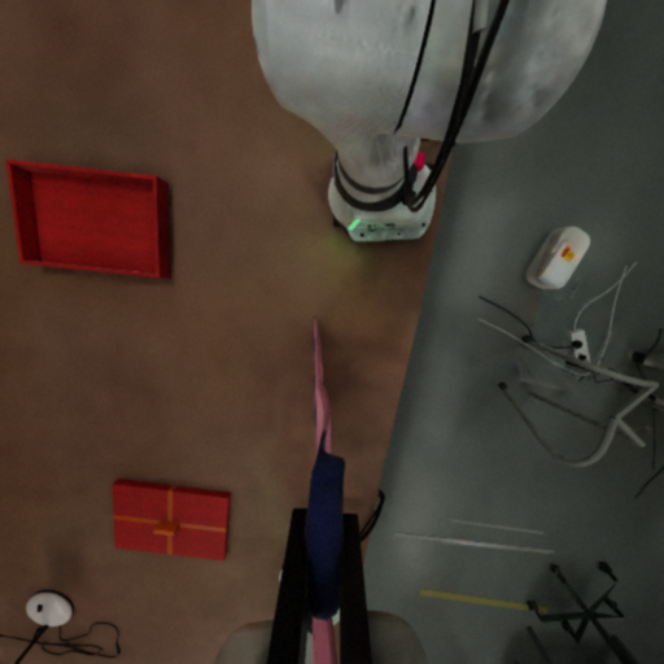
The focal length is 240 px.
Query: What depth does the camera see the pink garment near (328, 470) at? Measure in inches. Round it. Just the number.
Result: 3
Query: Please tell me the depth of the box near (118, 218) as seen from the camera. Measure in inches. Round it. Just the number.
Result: 22
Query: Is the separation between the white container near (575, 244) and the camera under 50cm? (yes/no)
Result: No.
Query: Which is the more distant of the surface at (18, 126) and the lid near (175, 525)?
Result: lid near (175, 525)
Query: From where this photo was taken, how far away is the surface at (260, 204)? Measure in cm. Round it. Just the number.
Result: 55
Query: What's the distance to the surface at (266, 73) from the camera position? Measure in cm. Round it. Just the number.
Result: 19
